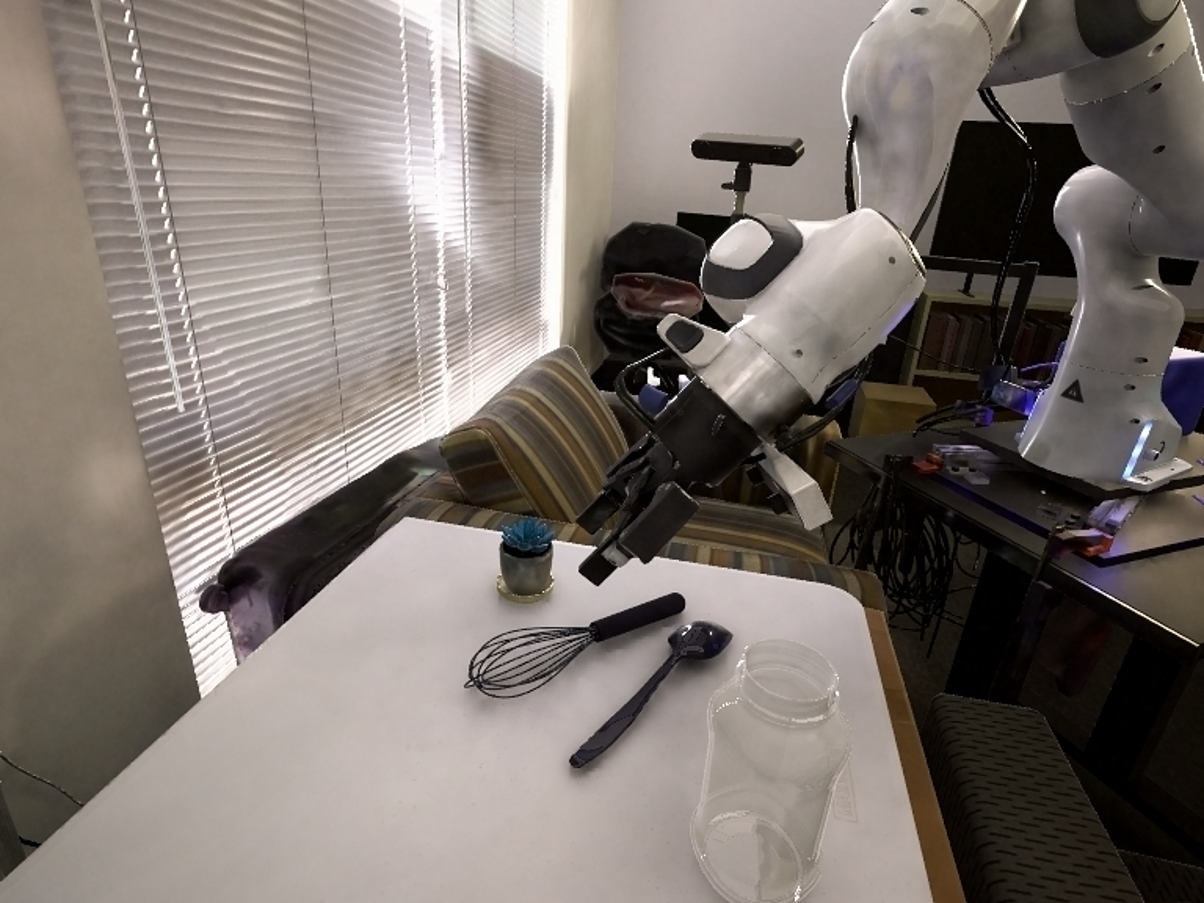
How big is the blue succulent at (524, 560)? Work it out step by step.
Actual span ≈ 8.4 cm
Edge pixels: (522, 595), (528, 520)
Span in the image = √((528 - 522)² + (595 - 520)²) = 75 px
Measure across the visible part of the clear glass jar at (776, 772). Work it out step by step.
Actual span ≈ 8.2 cm
Edge pixels: (705, 762), (837, 782)
Span in the image = √((837 - 705)² + (782 - 762)²) = 134 px
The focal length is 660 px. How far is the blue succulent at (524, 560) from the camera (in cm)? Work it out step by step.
Depth = focal length × actual span / span in the image = 660 × 8.4 / 75 = 73.9 cm
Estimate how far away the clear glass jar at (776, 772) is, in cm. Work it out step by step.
Depth = focal length × actual span / span in the image = 660 × 8.2 / 134 = 40.4 cm
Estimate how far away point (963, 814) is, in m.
0.604
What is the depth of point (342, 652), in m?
0.649
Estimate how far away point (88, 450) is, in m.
0.867
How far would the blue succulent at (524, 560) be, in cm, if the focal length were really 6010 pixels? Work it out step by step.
Depth = focal length × actual span / span in the image = 6010 × 8.4 / 75 = 673.1 cm
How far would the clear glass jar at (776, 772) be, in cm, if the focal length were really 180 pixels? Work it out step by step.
Depth = focal length × actual span / span in the image = 180 × 8.2 / 134 = 11.0 cm
